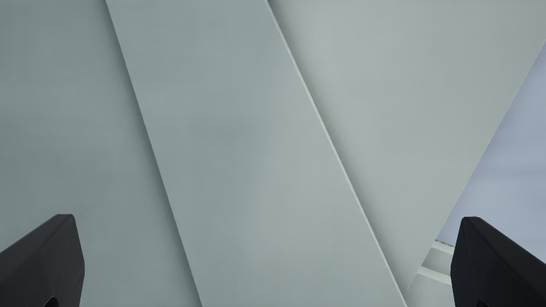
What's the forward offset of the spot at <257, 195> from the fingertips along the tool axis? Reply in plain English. 3.1 in more.
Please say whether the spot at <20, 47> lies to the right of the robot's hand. No.
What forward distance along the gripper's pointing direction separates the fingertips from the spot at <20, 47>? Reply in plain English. The spot at <20, 47>: 3.8 in.
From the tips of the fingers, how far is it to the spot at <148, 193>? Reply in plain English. approx 4.4 in
